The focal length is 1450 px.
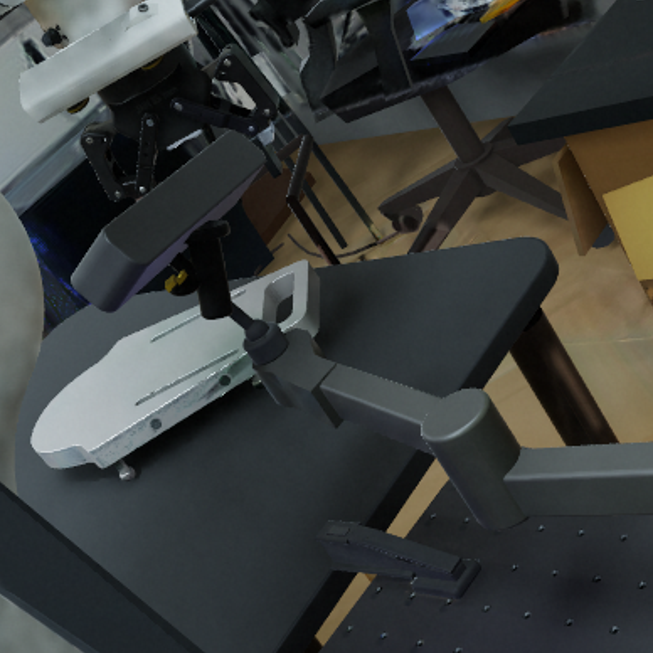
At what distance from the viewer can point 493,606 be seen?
79.5 centimetres

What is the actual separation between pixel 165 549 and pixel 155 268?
0.349m

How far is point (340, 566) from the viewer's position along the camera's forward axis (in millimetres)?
888

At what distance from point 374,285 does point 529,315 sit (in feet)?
0.648

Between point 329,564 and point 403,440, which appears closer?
point 403,440

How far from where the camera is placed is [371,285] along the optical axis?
1267 mm

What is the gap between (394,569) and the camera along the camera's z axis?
0.852 metres

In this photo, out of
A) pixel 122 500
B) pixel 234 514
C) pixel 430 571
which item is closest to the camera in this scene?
pixel 430 571

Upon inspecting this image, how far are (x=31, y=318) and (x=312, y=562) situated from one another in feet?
1.778

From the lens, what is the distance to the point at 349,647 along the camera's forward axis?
2.749ft

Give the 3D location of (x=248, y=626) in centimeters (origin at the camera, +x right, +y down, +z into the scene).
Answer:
(-5.0, 19.5, 94.6)

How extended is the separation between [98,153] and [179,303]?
37.8 centimetres

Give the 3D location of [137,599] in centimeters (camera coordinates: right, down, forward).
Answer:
(-5.7, 8.2, 44.2)

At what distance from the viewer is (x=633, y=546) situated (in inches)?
30.35

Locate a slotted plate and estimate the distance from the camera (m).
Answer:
(133, 377), 1.262 m

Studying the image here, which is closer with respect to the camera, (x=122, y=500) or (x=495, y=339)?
(x=495, y=339)

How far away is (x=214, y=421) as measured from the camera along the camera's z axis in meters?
1.217

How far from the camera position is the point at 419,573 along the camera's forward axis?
0.836 m
